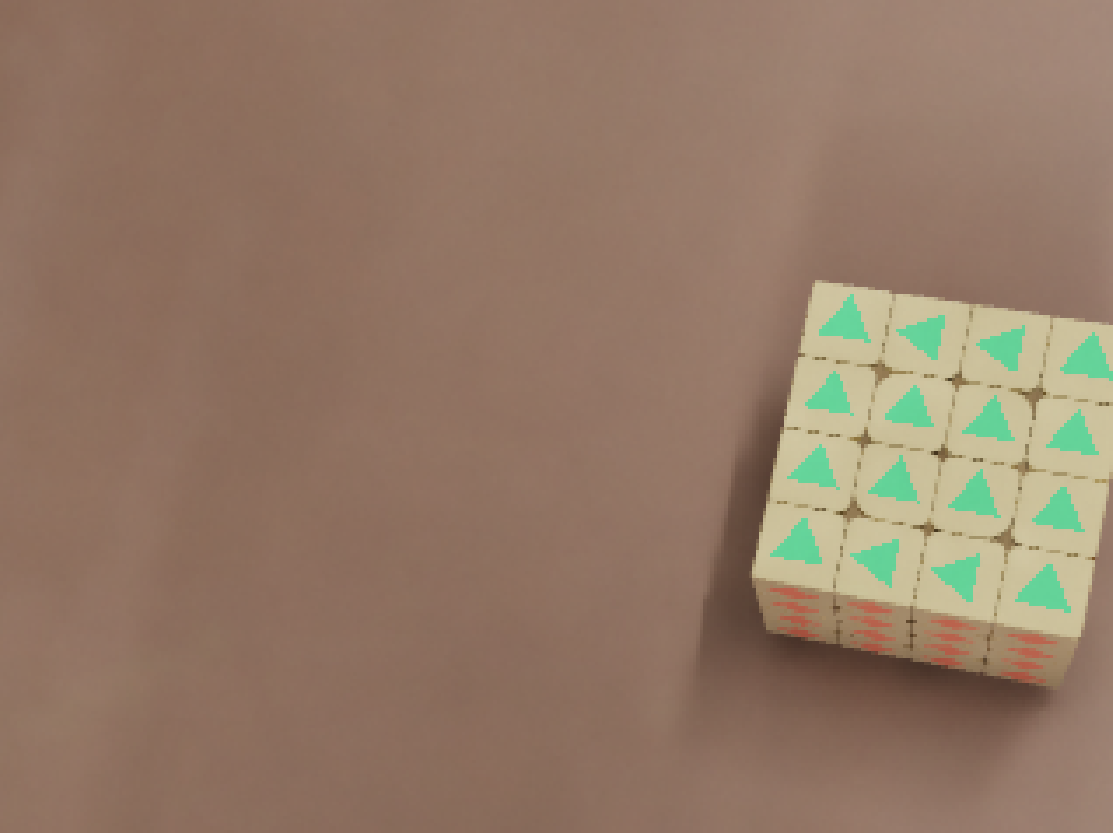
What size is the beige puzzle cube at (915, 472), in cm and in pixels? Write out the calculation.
Real span ~ 6.0 cm
Edges: (780, 445), (1105, 510)
Span in pixels = sqrt((1105 - 780)**2 + (510 - 445)**2) = 331 px
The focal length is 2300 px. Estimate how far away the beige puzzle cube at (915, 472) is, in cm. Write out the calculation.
Depth = focal length * real span / span in pixels = 2300 * 6.0 / 331 = 41.7 cm
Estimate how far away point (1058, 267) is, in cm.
49.3
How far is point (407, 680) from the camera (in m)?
0.511
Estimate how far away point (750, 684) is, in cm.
49.1
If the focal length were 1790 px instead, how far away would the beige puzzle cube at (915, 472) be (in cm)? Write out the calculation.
Depth = focal length * real span / span in pixels = 1790 * 6.0 / 331 = 32.4 cm
